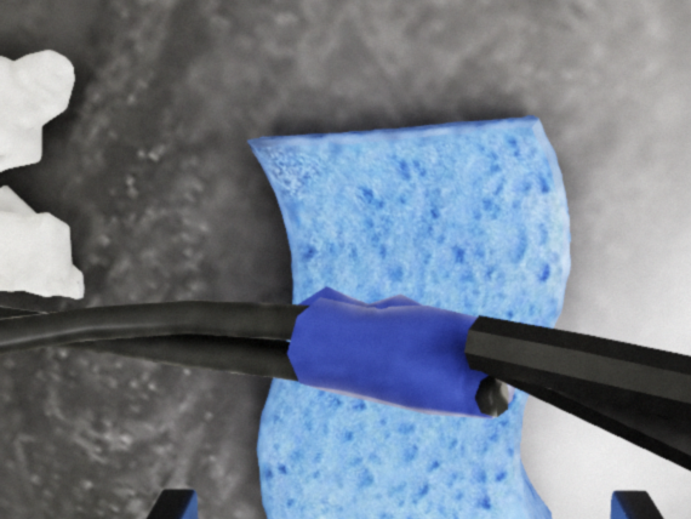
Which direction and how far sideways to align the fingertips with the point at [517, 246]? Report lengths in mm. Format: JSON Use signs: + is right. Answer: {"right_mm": 27}
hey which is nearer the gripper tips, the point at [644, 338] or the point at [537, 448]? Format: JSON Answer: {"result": "point at [537, 448]"}
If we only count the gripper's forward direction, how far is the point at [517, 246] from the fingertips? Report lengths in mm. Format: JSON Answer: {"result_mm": 18}
